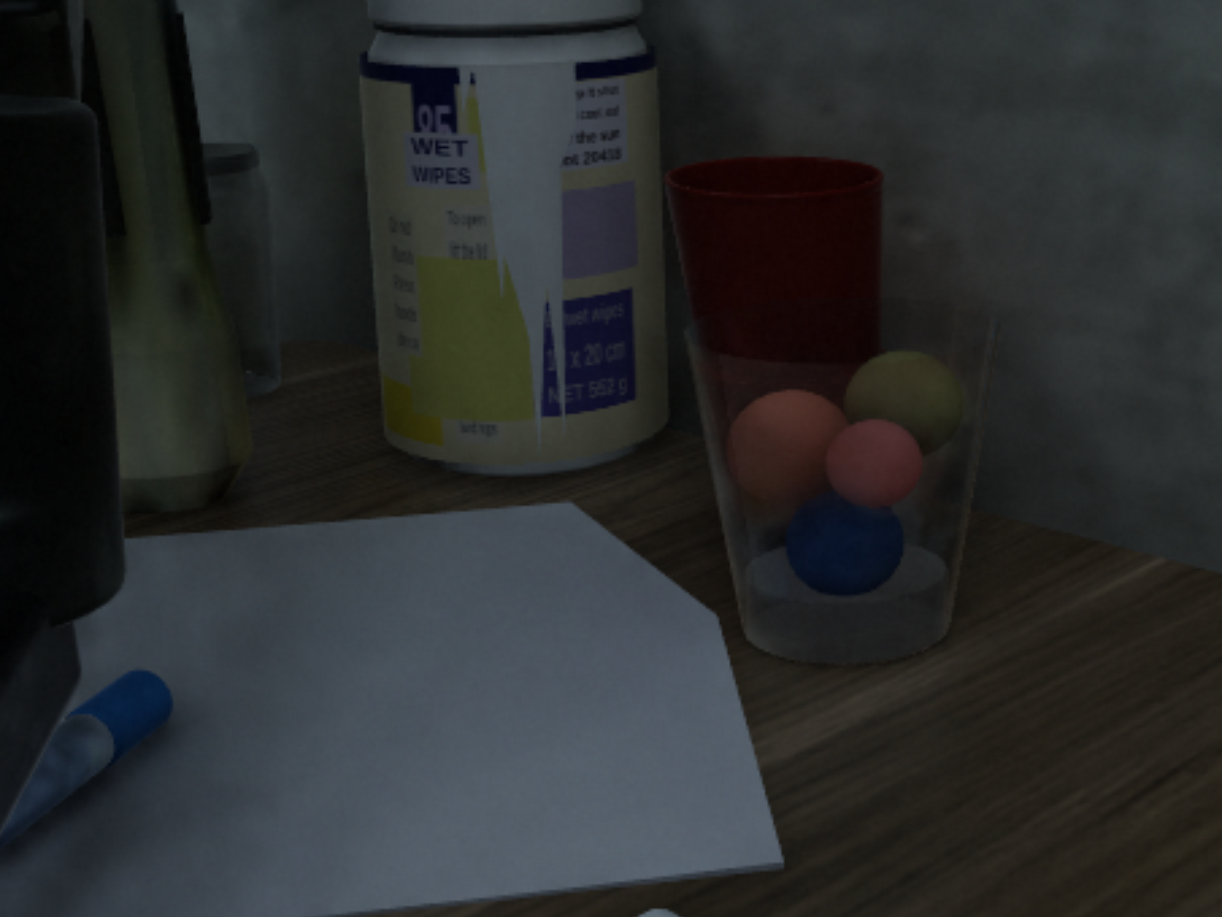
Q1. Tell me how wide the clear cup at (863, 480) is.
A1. 78 mm

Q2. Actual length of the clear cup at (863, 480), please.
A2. 120 mm

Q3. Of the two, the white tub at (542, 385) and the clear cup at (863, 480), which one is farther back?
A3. The white tub

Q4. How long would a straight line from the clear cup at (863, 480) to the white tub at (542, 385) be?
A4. 227 mm

